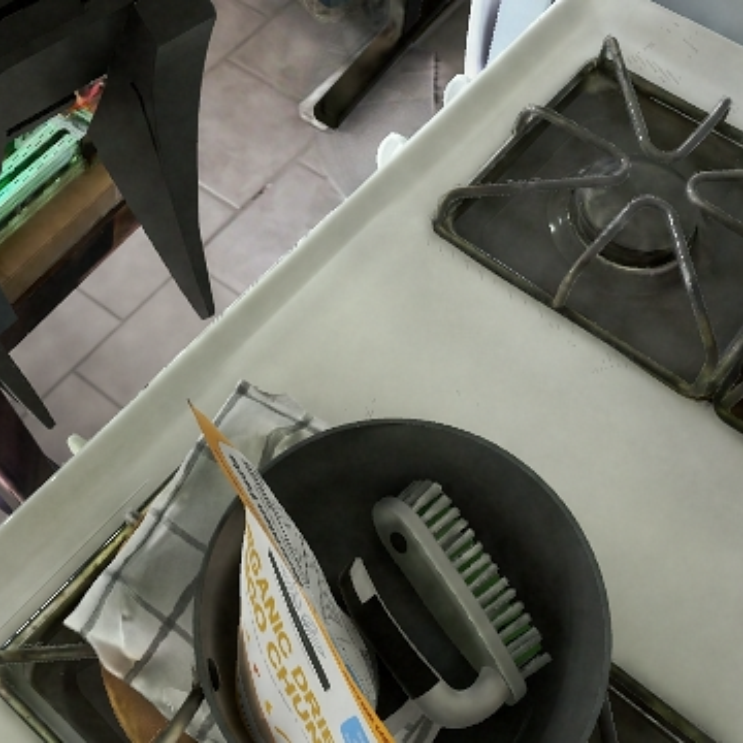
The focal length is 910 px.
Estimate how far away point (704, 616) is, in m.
0.496
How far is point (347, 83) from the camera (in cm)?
190.1
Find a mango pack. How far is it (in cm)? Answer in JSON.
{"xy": [327, 692], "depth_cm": 27.4}
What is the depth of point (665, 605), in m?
0.498
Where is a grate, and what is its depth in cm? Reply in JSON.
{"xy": [698, 304], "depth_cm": 55.0}
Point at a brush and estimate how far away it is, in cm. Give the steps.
Location: (428, 541)
Endpoints: (373, 516), (501, 704)
Apparent size = √((501 − 373)² + (704 − 516)²) = 227 px
Real size ≈ 10.1 cm
Distance = focal length × real size ÷ apparent size = 910 × 10.1 ÷ 227 = 40.5 cm
